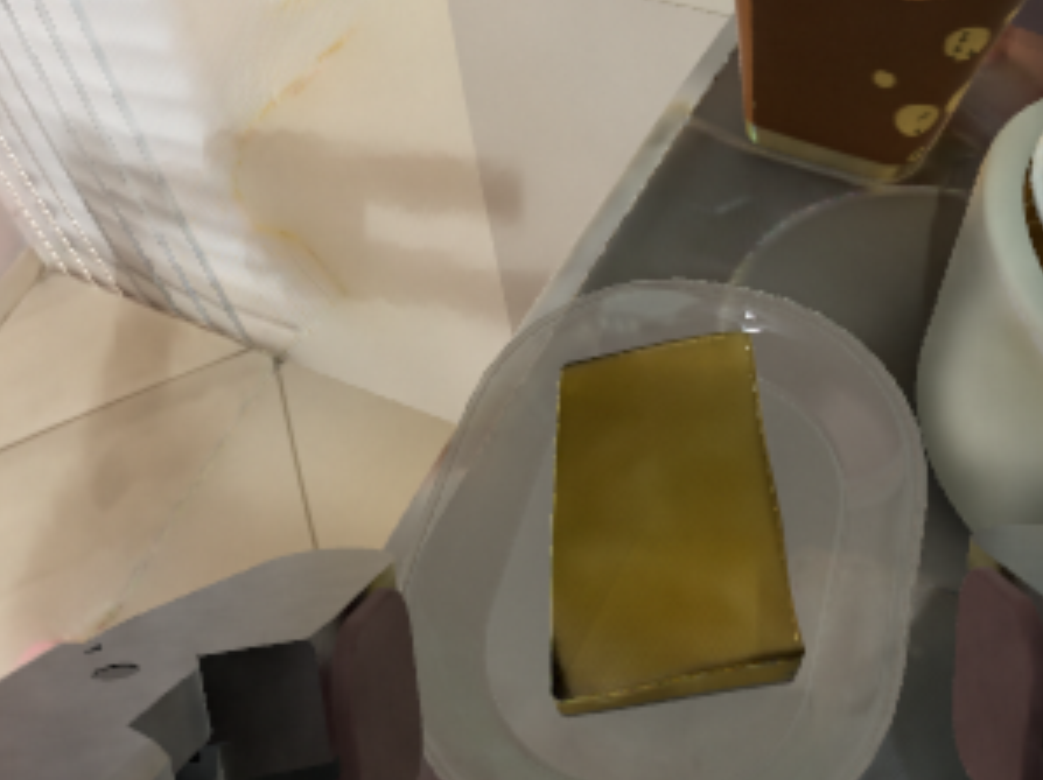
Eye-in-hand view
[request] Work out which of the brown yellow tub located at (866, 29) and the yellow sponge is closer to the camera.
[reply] the yellow sponge
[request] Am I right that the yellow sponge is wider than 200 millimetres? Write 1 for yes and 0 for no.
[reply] 0
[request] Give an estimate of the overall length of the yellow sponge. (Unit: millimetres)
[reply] approximately 120 millimetres
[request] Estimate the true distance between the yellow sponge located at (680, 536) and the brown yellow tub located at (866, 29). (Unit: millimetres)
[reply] approximately 217 millimetres
